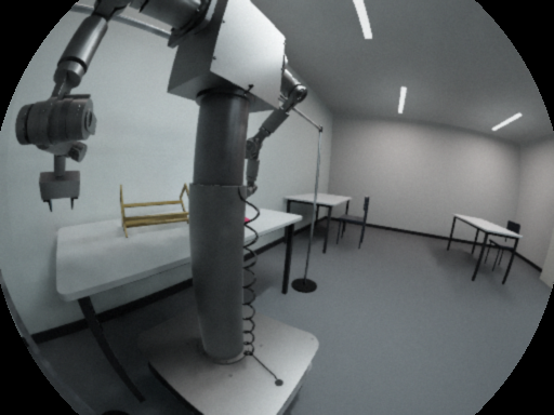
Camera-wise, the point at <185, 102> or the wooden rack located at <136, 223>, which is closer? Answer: the wooden rack located at <136, 223>
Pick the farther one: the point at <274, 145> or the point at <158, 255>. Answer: the point at <274, 145>
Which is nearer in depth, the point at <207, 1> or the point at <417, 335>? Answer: the point at <207, 1>
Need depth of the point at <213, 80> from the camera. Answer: 35.4 cm
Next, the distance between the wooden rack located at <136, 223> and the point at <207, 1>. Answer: 98.8 cm
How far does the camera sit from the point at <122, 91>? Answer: 85.6 cm
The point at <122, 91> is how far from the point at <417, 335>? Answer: 273.2 cm
